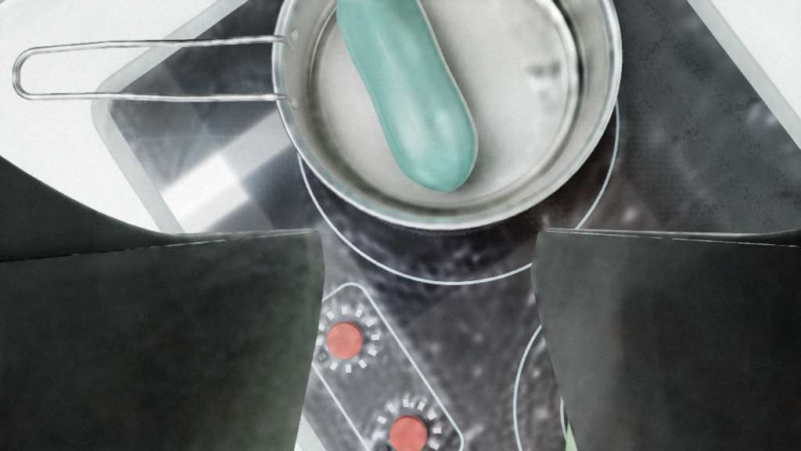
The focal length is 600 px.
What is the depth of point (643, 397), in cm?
6.8
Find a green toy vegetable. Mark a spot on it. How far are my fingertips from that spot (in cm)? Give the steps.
Where the fingertips would meet: at (428, 249), depth ≈ 11.4 cm
Green toy vegetable: at (445, 141), depth ≈ 17.2 cm
Forward = object depth − fingertip depth = 17.2 − 11.4 = 5.8 cm
Right of the fingertips ≈ 0.8 cm
Down from the fingertips ≈ -2.9 cm
Distance = √(forward² + right² + down²) = √(5.8² + 0.8² + (-2.9)²) = 6.5 cm
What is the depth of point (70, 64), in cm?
21.6
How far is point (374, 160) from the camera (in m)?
0.20
